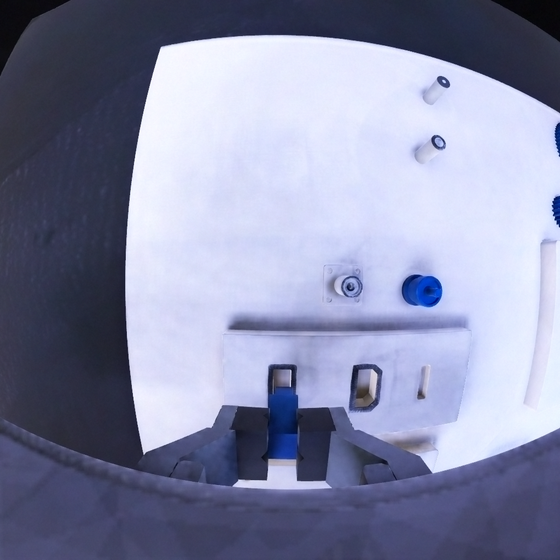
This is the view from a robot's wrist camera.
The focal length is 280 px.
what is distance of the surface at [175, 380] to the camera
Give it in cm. 12.3
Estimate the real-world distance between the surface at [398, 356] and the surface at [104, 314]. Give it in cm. 14.6
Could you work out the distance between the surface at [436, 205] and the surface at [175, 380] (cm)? 15.1
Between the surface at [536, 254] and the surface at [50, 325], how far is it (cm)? 29.4
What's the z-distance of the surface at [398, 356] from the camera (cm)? 11.3
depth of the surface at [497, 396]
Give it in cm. 12.3
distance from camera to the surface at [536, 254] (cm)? 12.1
